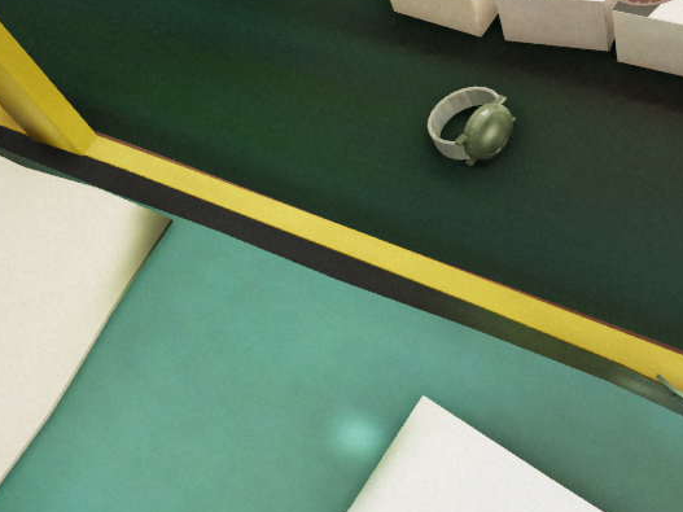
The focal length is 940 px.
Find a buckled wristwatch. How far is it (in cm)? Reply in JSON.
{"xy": [477, 141], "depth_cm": 76.9}
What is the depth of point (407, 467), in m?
0.653
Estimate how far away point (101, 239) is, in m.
0.879
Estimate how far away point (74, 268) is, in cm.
87.1
